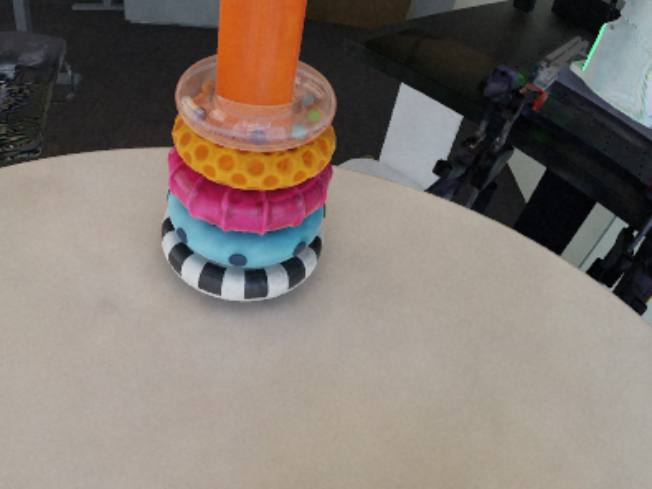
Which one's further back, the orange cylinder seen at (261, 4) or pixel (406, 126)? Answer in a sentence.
Between the orange cylinder seen at (261, 4) and pixel (406, 126), the more distant from the lens is pixel (406, 126).
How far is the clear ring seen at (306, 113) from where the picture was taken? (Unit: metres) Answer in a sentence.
From the lens, the clear ring seen at (306, 113) is about 0.215 m away.
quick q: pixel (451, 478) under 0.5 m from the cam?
Yes.
